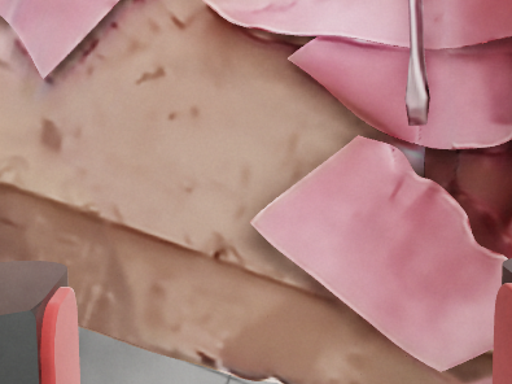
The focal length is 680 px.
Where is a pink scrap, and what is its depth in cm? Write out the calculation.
Pixel: (371, 258)
Endpoints: (351, 308), (449, 194)
Size in the image = √((449 - 351)² + (308 - 194)²) = 150 px
Physical size ≈ 5.6 cm
Distance = focal length × physical size / size in the image = 680 × 5.6 / 150 = 25.4 cm
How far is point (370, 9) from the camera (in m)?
0.25
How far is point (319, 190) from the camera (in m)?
0.25
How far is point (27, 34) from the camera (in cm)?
26.0
